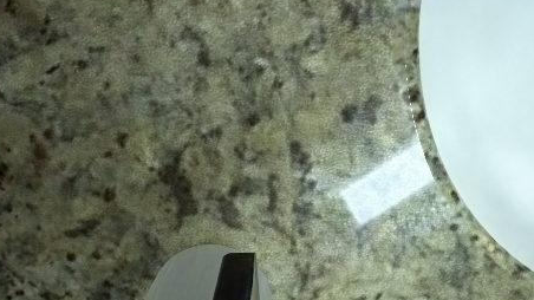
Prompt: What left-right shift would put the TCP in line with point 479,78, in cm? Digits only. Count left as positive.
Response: -7.9

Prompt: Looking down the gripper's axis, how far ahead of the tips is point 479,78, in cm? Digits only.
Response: 30.8

